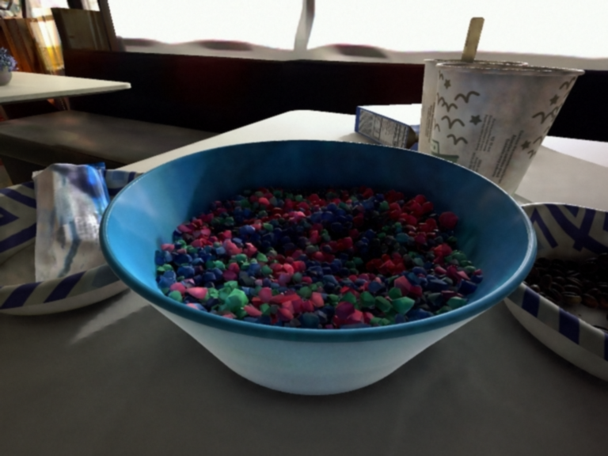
Depth to the blue bowl located at (507, 248), please. Report lengths in millimeters. Approx. 121 millimeters
The spot at pixel (450, 223) and the paper coffee cup located at (473, 132): how much farther off is the second one in millimeters? Approx. 49 millimeters
The spot at pixel (507, 93) — depth in millimeters? Approx. 194 millimeters
does the spot at pixel (13, 101) exceed 400 millimeters in distance from the camera
Answer yes or no. Yes
Looking at this photo, what's the depth of the spot at pixel (257, 420) in millimeters? Approx. 122 millimeters
How far away from the viewer does the spot at pixel (3, 85) sit in millimeters? Approx. 926 millimeters
Estimate how far from the lens the spot at pixel (22, 352) is. Report lengths in millimeters. Approx. 146 millimeters
